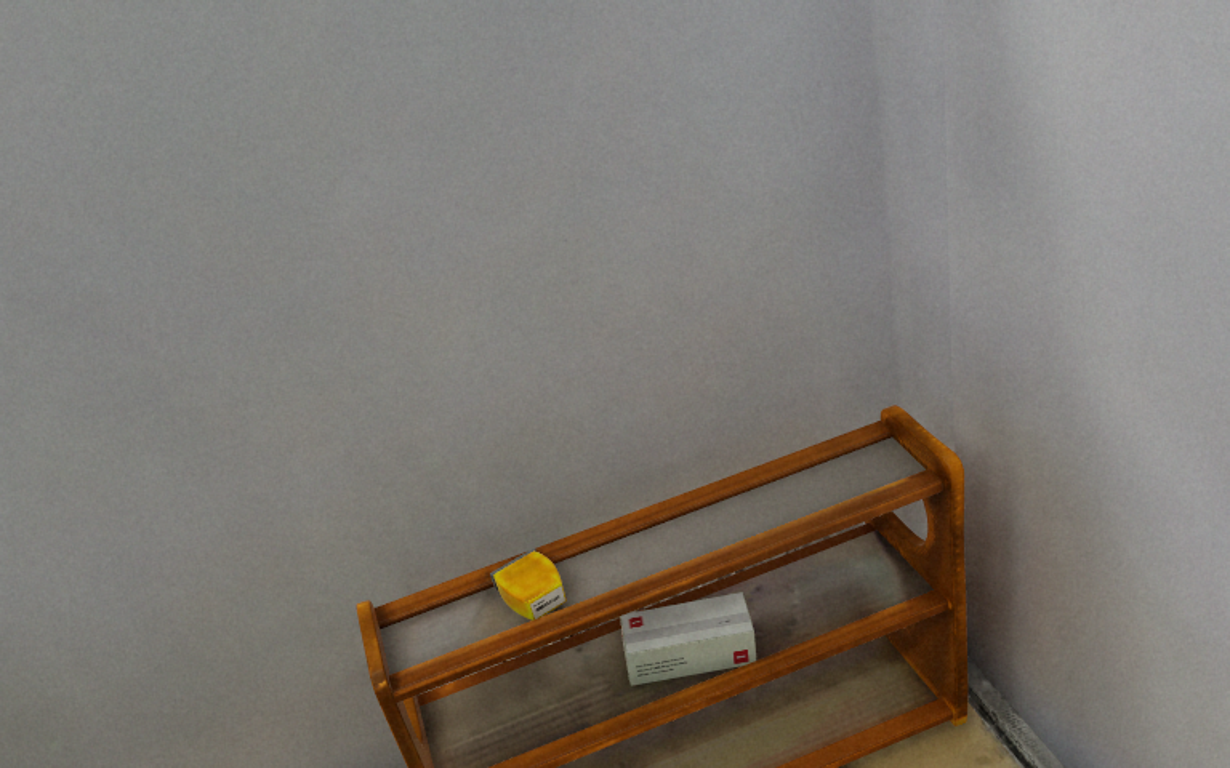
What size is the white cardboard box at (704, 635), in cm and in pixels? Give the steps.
True size ≈ 11.2 cm
Opposite edges: (624, 650), (752, 627)
Size in pixels = √((752 − 624)² + (650 − 627)²) = 130 px
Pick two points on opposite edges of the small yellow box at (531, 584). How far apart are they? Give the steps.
True size ≈ 4.8 cm
Opposite edges: (504, 601), (557, 570)
Size in pixels = √((557 − 504)² + (601 − 570)²) = 61 px
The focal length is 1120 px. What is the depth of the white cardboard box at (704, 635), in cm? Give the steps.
Depth = focal length × true size / size in pixels = 1120 × 11.2 / 130 = 96.5 cm
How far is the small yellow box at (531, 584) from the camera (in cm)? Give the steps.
Depth = focal length × true size / size in pixels = 1120 × 4.8 / 61 = 88.1 cm
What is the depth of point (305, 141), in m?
0.826
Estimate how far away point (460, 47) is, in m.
0.830
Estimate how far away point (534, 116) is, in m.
0.872
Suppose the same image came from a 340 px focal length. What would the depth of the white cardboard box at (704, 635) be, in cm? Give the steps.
Depth = focal length × true size / size in pixels = 340 × 11.2 / 130 = 29.3 cm
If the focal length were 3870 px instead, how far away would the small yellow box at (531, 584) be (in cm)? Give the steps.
Depth = focal length × true size / size in pixels = 3870 × 4.8 / 61 = 304.5 cm
